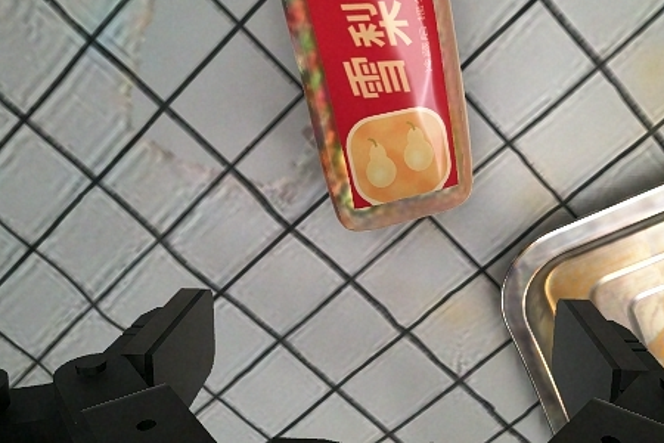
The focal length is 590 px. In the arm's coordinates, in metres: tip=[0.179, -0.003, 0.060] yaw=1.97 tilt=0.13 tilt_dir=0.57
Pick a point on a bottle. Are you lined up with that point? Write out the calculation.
Bottle: at (356, 81)
Spot straight below the gripper: (382, 219)
Error right in the picture ≈ -0.010 m
Error up in the picture ≈ 0.051 m
Picture right, in the arm's axes = (cos(yaw), sin(yaw)) = (cos(1.97), sin(1.97)) = (-0.389, 0.921)
Picture up, in the arm's axes = (-sin(yaw), cos(yaw)) = (-0.921, -0.389)
Move = error right × picture right + error up × picture up = -0.010 × (-0.389, 0.921) + 0.051 × (-0.921, -0.389) = (-0.043, -0.029) m
Goal = tip + move = (0.179, -0.003) + (-0.043, -0.029) = (0.136, -0.032) m
Length of the move = √((-0.043)² + (-0.029)²) = 0.052 m
Lined up (within 0.02 m)? 0.052 ≥ 0.02, so no
